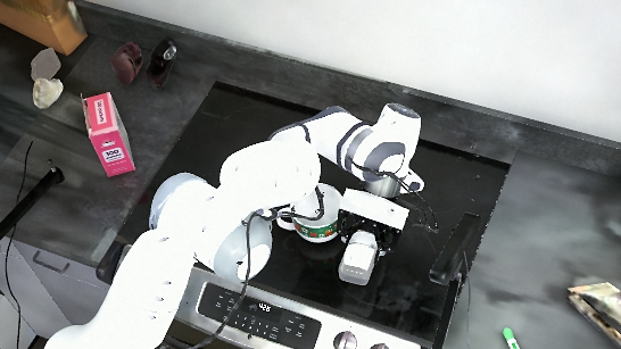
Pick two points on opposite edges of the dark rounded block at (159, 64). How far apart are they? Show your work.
True size ≈ 12.9 cm
Edge pixels: (152, 86), (168, 41)
Apparent size = sqrt((168 - 152)^2 + (86 - 41)^2) = 48 px
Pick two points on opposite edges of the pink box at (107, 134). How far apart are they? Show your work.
True size ≈ 19.4 cm
Edge pixels: (94, 95), (120, 173)
Apparent size = sqrt((120 - 94)^2 + (173 - 95)^2) = 82 px
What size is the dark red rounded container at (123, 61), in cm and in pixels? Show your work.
True size ≈ 9.8 cm
Edge pixels: (116, 77), (138, 46)
Apparent size = sqrt((138 - 116)^2 + (77 - 46)^2) = 38 px
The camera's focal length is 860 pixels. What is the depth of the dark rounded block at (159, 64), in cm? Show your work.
Depth = focal length * true size / apparent size = 860 * 12.9 / 48 = 231.1 cm
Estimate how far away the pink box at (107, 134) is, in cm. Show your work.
Depth = focal length * true size / apparent size = 860 * 19.4 / 82 = 203.5 cm
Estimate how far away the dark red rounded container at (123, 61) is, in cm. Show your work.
Depth = focal length * true size / apparent size = 860 * 9.8 / 38 = 221.8 cm
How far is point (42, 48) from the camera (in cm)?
234.6
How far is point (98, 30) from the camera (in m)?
2.341
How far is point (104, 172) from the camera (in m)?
2.116
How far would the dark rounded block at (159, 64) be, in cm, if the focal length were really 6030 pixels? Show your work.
Depth = focal length * true size / apparent size = 6030 * 12.9 / 48 = 1620.6 cm
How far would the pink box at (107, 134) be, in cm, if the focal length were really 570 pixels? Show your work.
Depth = focal length * true size / apparent size = 570 * 19.4 / 82 = 134.9 cm
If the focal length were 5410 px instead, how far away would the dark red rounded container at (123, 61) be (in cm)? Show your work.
Depth = focal length * true size / apparent size = 5410 * 9.8 / 38 = 1395.2 cm
